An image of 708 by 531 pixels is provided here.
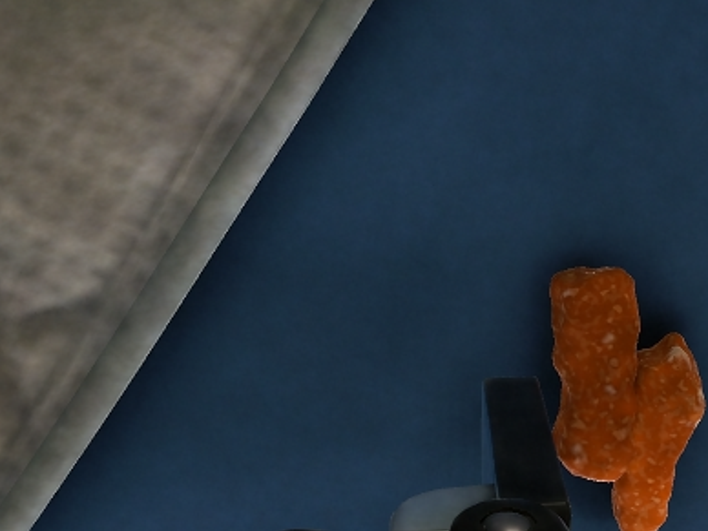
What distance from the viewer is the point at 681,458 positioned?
18.9 centimetres

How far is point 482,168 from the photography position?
0.177 m

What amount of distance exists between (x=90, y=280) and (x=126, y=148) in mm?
19

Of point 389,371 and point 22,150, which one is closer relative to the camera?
point 22,150

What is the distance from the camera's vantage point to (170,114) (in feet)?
0.535

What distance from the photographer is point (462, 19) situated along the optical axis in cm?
17.2

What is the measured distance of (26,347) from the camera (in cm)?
17.4

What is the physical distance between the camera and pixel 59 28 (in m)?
0.159

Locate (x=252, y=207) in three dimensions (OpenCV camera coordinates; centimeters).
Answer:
(-1.4, -0.8, 17.8)

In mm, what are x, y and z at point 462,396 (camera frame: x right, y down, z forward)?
(16, 19, 186)

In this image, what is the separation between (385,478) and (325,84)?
0.195 ft

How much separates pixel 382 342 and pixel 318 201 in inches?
0.90

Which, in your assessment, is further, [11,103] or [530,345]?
[530,345]

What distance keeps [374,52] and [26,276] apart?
0.181 ft

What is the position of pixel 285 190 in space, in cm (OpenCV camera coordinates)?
(-1.0, -1.0, 17.8)

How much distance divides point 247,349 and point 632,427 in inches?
2.21

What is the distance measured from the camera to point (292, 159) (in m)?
0.177

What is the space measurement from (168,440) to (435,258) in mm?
48

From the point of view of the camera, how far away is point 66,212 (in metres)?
0.167

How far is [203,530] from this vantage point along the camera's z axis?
192mm
